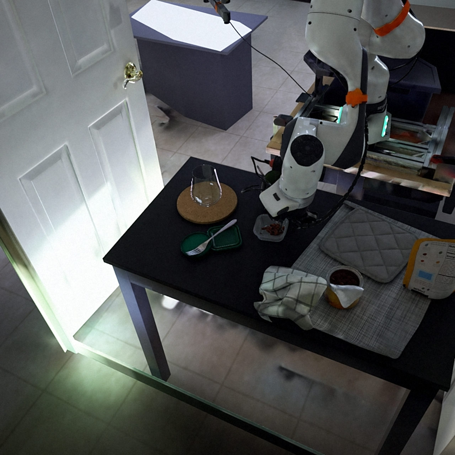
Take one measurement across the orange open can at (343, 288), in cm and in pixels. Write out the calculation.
Real size ≈ 10.5 cm
Edge pixels: (341, 309), (347, 266)
Apparent size = √((347 − 341)² + (309 − 266)²) = 43 px
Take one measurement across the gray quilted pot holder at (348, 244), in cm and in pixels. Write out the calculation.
Real size ≈ 21.2 cm
Edge pixels: (335, 225), (406, 263)
Apparent size = √((406 − 335)² + (263 − 225)²) = 81 px
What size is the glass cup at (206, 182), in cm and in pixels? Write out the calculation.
Real size ≈ 12.2 cm
Edge pixels: (206, 164), (206, 206)
Apparent size = 206 − 164 = 42 px
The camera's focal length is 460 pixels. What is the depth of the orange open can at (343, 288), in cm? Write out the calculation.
Distance from the camera = focal length × real size ÷ apparent size = 460 × 10.5 ÷ 43 = 112.3 cm
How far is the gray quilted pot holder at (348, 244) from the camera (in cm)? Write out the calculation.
Distance from the camera = focal length × real size ÷ apparent size = 460 × 21.2 ÷ 81 = 120.4 cm
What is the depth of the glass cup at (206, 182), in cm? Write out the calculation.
Distance from the camera = focal length × real size ÷ apparent size = 460 × 12.2 ÷ 42 = 133.6 cm
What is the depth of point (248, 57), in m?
2.857
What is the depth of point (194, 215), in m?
1.347
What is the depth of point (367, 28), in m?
1.259
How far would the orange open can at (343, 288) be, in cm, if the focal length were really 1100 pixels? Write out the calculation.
Distance from the camera = focal length × real size ÷ apparent size = 1100 × 10.5 ÷ 43 = 268.6 cm
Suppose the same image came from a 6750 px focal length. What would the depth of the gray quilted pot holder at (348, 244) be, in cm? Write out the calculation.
Distance from the camera = focal length × real size ÷ apparent size = 6750 × 21.2 ÷ 81 = 1766.7 cm
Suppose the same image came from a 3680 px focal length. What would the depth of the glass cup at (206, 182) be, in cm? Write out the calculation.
Distance from the camera = focal length × real size ÷ apparent size = 3680 × 12.2 ÷ 42 = 1069.0 cm
